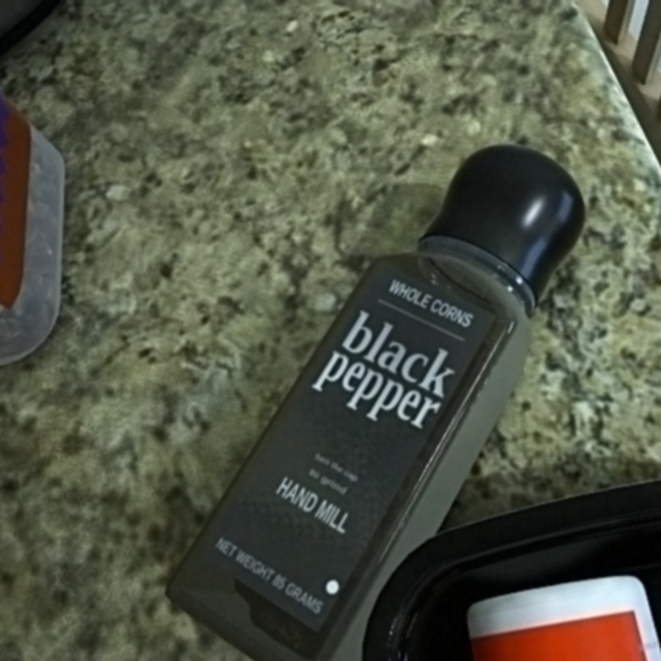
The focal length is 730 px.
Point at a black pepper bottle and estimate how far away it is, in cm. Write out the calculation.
Pixel: (340, 493)
Opposite edges: (244, 654), (496, 257)
Apparent size = sqrt((496 - 244)^2 + (654 - 257)^2) = 470 px
Physical size ≈ 13.5 cm
Depth = focal length * physical size / apparent size = 730 * 13.5 / 470 = 21.0 cm
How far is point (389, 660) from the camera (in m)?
0.194
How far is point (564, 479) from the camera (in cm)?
24.6
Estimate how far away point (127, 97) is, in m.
0.345
